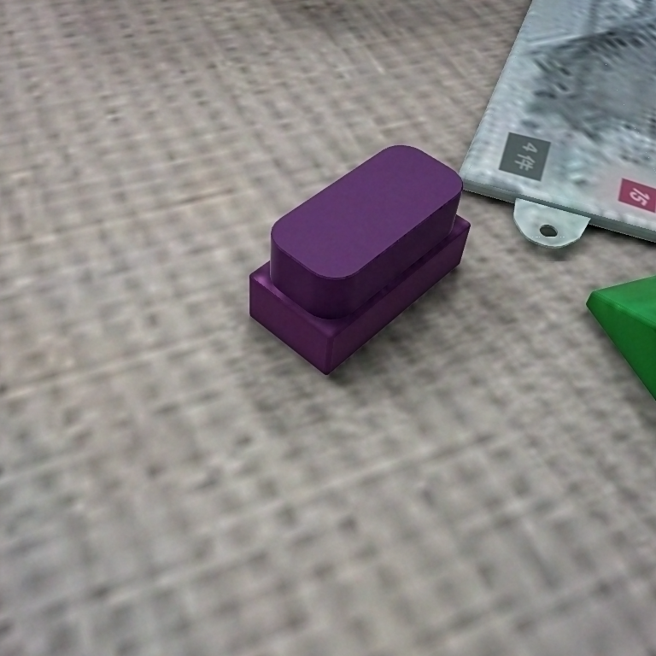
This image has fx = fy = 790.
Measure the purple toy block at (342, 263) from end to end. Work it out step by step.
Actual size ≈ 7.2 cm
Edge pixels: (266, 328), (453, 170)
Apparent size = √((453 - 266)² + (328 - 170)²) = 245 px
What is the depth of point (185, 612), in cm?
18.0
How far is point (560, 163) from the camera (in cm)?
28.2
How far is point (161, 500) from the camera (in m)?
0.197
